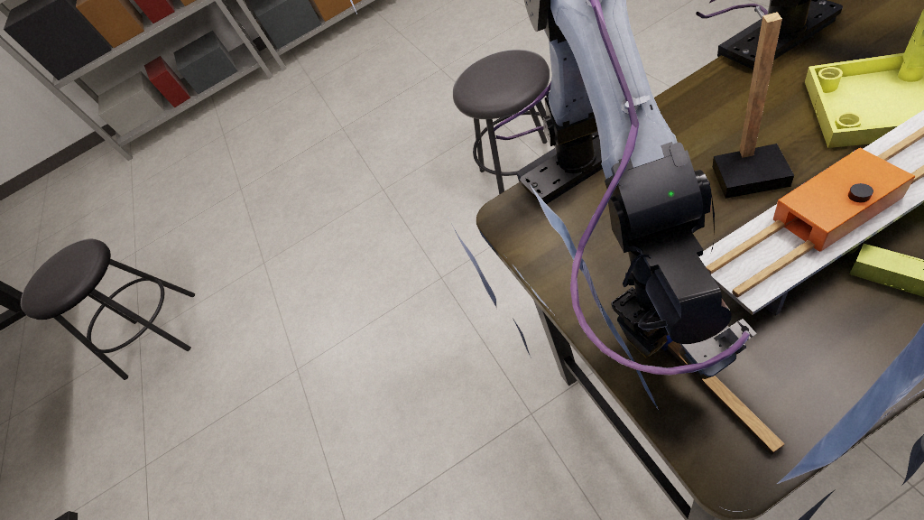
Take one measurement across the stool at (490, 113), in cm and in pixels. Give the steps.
Real size ≈ 39.7 cm
Edges: (474, 160), (513, 49)
Size in the image = √((513 − 474)² + (160 − 49)²) = 118 px
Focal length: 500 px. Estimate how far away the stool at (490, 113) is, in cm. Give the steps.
Distance from the camera = focal length × real size ÷ size in the image = 500 × 39.7 ÷ 118 = 168.2 cm
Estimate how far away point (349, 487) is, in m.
1.446
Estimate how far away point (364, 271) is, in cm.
192.9
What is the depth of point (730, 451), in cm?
56.5
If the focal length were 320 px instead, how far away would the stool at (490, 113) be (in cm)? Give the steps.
Distance from the camera = focal length × real size ÷ size in the image = 320 × 39.7 ÷ 118 = 107.7 cm
